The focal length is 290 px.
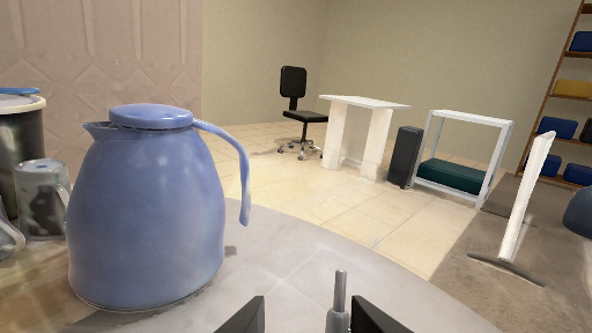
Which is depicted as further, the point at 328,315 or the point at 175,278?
the point at 175,278

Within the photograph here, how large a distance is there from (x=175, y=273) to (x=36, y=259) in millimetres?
168

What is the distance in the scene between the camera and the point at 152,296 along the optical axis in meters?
0.252

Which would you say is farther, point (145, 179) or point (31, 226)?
point (31, 226)

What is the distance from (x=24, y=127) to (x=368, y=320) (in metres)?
0.435

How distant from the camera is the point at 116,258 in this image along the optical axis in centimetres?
23.4

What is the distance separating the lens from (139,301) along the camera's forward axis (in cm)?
25.0

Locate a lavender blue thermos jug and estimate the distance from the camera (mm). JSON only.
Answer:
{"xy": [147, 219], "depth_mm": 234}

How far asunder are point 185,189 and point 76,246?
0.098m

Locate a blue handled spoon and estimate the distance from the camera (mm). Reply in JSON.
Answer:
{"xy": [31, 89], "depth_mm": 393}

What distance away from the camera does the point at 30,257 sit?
0.303 meters

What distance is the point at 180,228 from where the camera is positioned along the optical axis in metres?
0.248

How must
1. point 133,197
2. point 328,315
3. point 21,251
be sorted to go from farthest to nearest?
point 21,251 > point 133,197 > point 328,315

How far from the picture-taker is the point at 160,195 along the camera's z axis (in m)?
0.237

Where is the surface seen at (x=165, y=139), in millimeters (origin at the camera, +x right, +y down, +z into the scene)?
(-110, -23, 246)

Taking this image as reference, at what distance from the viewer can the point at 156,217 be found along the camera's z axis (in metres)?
0.237

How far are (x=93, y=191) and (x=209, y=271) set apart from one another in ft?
0.419

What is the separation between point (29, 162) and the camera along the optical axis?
0.333m

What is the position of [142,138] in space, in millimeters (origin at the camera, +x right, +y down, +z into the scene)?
(-125, -23, 239)
